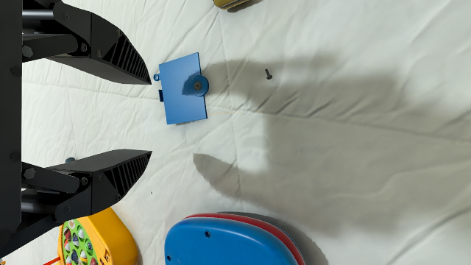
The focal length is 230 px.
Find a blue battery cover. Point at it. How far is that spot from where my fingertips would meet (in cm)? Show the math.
Where the fingertips would meet: pixel (138, 117), depth ≈ 17.9 cm
Blue battery cover: pixel (184, 88), depth ≈ 20.0 cm
Ahead = object depth - fingertip depth = 20.0 - 17.9 = 2.1 cm
Right of the fingertips ≈ 3.1 cm
Down from the fingertips ≈ -2.6 cm
Straight-line distance = √(ahead² + right² + down²) = √(2.1² + 3.1² + (-2.6)²) = 4.6 cm
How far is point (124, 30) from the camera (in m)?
0.25
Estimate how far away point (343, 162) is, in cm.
13.6
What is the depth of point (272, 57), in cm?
15.3
